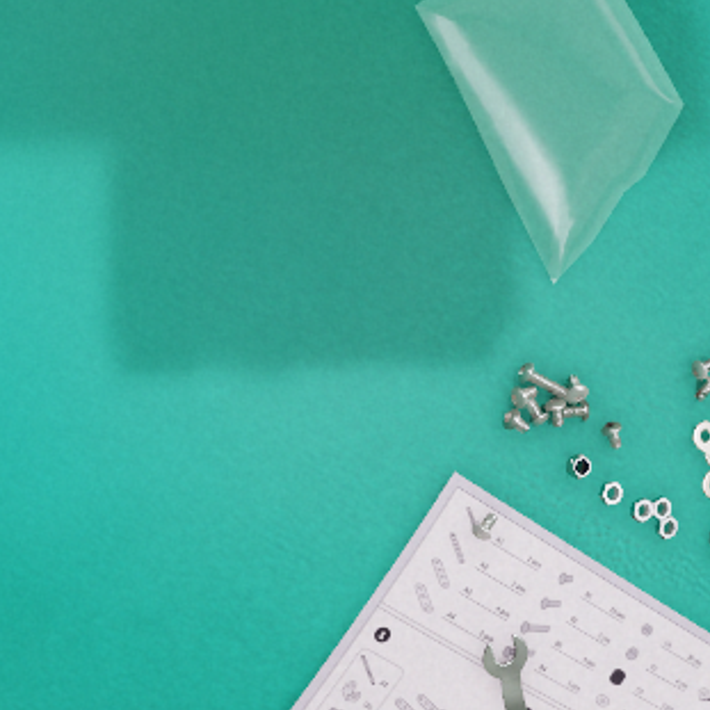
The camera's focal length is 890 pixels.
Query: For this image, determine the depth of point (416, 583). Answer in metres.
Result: 0.254m
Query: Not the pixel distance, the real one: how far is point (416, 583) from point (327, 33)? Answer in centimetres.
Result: 16.5cm
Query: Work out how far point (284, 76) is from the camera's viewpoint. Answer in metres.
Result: 0.255m
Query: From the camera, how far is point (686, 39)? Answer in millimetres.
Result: 286mm
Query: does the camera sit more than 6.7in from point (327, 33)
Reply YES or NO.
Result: YES
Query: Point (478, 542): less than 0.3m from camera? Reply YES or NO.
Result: YES
